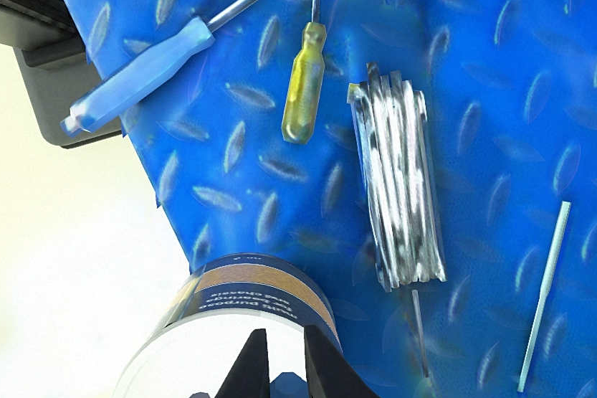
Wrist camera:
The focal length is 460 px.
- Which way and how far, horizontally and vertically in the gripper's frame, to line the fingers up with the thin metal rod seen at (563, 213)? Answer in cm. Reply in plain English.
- The in-plane displacement from the gripper axis to the thin metal rod seen at (563, 213) amounts to 16.9 cm to the right and 4.0 cm down.
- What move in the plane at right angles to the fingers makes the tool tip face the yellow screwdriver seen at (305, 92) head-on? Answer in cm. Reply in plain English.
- Shift 1.9 cm to the right and 3.0 cm up.
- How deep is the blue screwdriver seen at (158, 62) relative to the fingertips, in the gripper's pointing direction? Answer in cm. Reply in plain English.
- About 16.1 cm.
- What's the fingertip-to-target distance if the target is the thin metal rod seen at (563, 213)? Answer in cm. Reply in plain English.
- approx 22.8 cm
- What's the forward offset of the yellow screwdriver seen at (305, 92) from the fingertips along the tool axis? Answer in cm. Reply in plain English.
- Approx. 15.3 cm.
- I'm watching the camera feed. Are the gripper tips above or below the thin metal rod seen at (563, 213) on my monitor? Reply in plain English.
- The gripper tips appear below the thin metal rod seen at (563, 213) in the shot.
